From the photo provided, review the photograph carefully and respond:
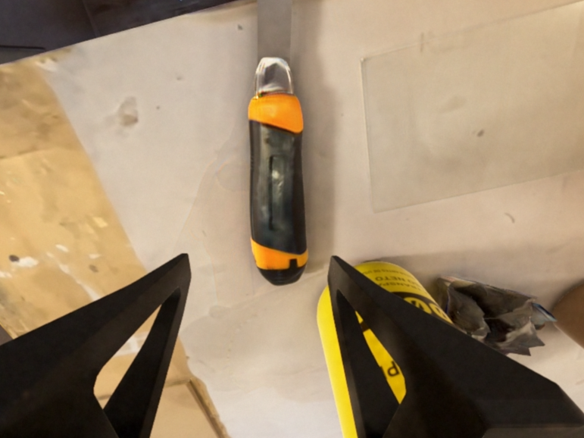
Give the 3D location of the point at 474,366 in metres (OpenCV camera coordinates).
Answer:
(0.033, 0.027, 0.052)

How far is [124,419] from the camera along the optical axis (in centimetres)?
7.7

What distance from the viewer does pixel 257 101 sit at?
0.15 metres

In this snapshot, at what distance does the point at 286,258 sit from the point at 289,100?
11.1cm

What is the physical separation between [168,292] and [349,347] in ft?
0.22

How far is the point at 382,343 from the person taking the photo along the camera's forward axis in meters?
0.07

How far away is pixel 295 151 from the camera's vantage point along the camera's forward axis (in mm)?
163

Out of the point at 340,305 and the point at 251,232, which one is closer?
the point at 340,305

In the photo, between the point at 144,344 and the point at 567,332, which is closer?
the point at 144,344

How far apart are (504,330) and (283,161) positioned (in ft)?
0.79

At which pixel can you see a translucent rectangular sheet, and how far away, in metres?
(434, 122), 0.180 metres

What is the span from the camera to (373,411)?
8.7 centimetres

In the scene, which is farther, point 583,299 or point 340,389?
point 583,299

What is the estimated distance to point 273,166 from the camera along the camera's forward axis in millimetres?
163

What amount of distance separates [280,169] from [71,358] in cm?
13.7

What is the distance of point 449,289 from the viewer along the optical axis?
0.23 meters

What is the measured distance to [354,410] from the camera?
0.09 m

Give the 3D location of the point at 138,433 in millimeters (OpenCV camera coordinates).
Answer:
(-46, 63, 76)
